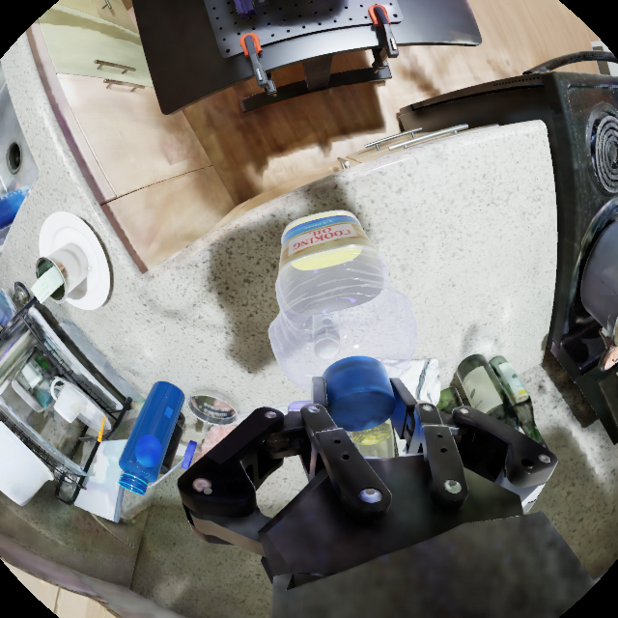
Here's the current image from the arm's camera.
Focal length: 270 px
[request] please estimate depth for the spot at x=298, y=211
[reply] 15 inches
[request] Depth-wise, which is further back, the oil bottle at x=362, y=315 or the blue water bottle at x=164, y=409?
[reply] the blue water bottle
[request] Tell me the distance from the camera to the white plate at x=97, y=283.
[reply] 17 inches
